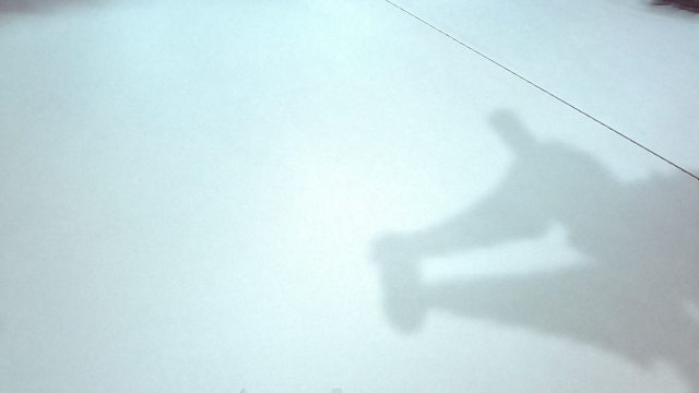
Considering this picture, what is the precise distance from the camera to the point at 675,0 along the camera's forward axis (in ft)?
1.320
